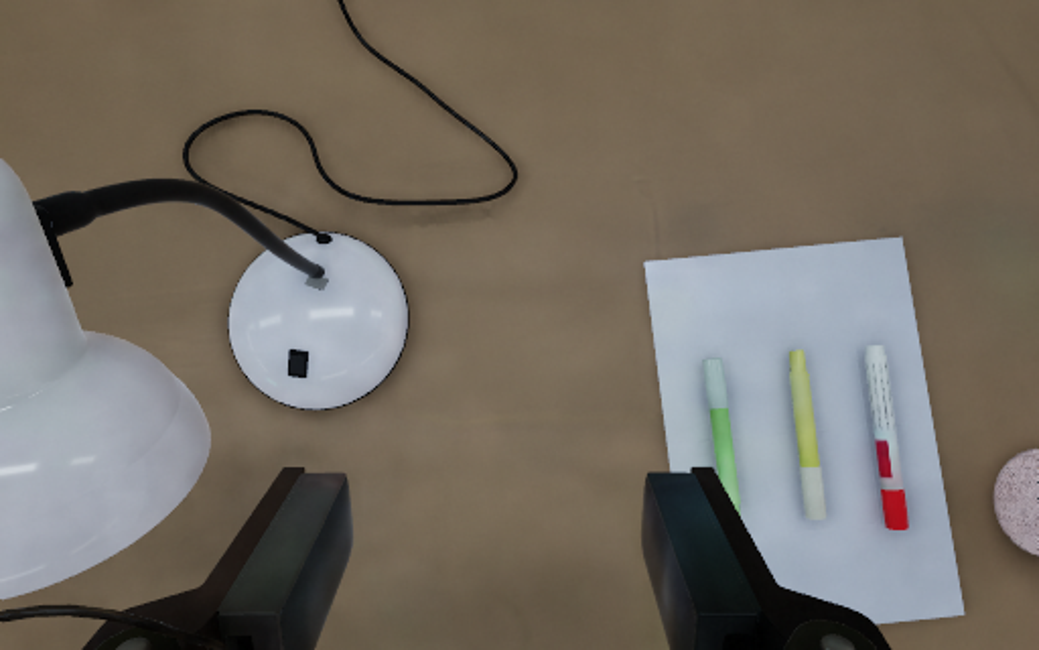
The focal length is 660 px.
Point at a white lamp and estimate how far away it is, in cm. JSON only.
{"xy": [102, 451], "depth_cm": 21.2}
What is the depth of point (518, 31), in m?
0.56
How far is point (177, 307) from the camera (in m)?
0.53
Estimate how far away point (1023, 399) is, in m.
0.53
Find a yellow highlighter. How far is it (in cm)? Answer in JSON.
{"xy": [804, 433], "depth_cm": 50.8}
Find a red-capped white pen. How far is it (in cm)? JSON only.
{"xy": [879, 421], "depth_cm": 51.1}
